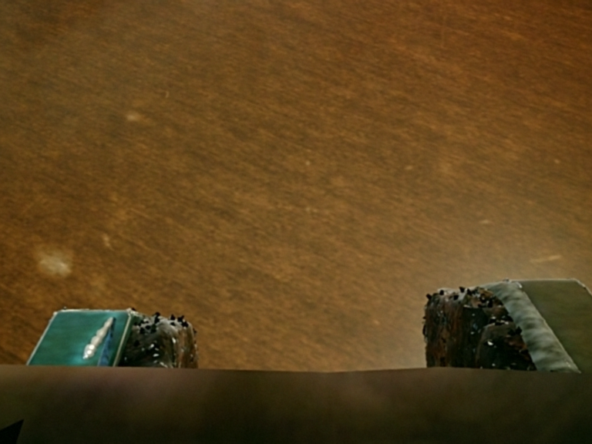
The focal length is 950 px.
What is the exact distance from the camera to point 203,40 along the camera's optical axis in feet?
1.276

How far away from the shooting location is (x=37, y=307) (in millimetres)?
293

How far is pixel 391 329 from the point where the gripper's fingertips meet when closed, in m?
0.166

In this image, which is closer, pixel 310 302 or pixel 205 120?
pixel 310 302

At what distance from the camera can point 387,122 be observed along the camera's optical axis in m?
0.348

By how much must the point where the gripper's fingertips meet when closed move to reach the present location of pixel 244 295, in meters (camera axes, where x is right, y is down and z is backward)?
(-0.018, 0.009, -0.174)

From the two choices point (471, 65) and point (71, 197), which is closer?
point (71, 197)

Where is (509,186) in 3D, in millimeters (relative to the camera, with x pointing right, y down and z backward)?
(72, -12, -322)

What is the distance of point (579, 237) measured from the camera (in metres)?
0.305

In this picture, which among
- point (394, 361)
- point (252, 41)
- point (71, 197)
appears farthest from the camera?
point (252, 41)

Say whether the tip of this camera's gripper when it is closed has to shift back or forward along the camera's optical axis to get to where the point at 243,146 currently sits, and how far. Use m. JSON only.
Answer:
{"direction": "forward", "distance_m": 0.223}

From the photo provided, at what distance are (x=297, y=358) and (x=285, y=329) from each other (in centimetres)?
1.1

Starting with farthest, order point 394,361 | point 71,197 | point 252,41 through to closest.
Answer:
point 252,41 → point 71,197 → point 394,361

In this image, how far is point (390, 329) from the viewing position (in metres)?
0.282

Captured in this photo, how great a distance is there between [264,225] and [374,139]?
57 mm

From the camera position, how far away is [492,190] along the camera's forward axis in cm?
32.1

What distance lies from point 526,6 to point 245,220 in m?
0.164

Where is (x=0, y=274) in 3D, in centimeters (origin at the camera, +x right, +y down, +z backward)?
(-9.5, 1.7, -30.3)

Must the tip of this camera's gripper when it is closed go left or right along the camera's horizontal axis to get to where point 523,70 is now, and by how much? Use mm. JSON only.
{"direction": "right", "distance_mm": 85}

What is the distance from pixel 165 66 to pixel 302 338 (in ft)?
0.479

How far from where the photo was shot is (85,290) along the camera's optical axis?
29.7cm

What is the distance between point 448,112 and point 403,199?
49 millimetres

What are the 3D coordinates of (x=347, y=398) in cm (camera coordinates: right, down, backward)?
(0.2, 0.6, -3.3)

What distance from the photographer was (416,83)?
363mm

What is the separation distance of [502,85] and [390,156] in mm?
58

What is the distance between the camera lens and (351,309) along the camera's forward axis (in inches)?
11.34

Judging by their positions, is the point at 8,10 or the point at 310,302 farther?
the point at 8,10
